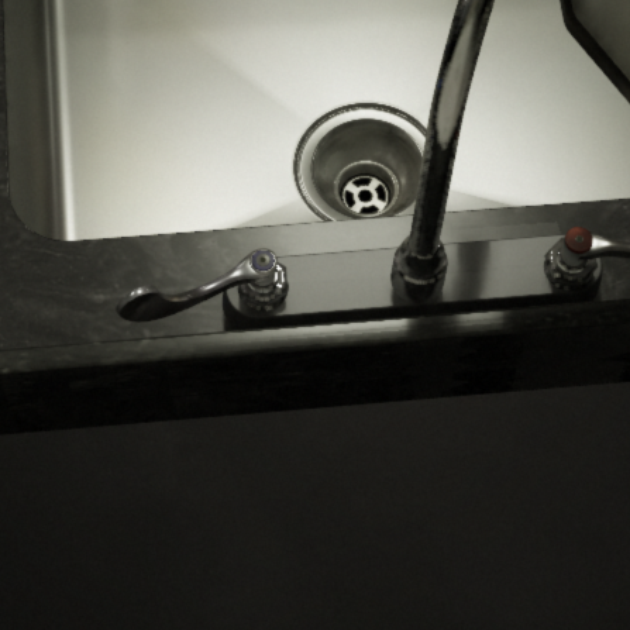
- the faucet handle near <581, 245> distance from lens: 4 feet
- range to the spot at pixel <202, 221>: 4 feet
- the spot at pixel <230, 405> distance from the spot at pixel <192, 207>: 1 foot
- nearer of the spot at pixel <582, 254> and the spot at pixel <192, 207>: the spot at pixel <582, 254>
